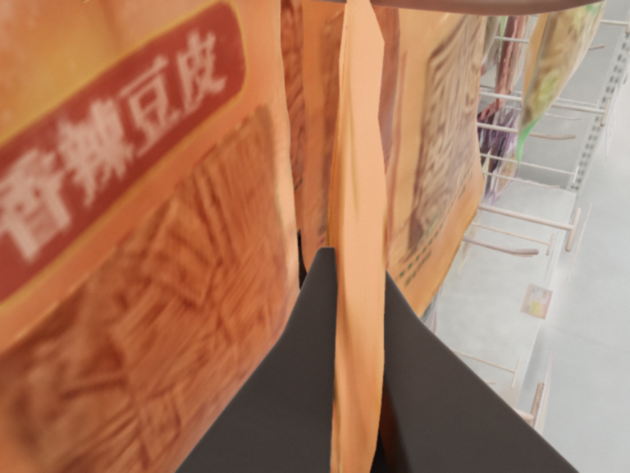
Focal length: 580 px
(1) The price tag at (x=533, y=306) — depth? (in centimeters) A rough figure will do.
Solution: Roughly 115 centimetres
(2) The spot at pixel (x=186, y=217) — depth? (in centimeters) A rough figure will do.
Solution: Roughly 18 centimetres
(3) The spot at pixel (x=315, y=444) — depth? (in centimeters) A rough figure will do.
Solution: Roughly 6 centimetres
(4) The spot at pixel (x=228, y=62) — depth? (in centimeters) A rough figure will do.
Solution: Roughly 18 centimetres
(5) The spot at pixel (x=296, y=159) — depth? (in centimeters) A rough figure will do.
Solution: Roughly 38 centimetres
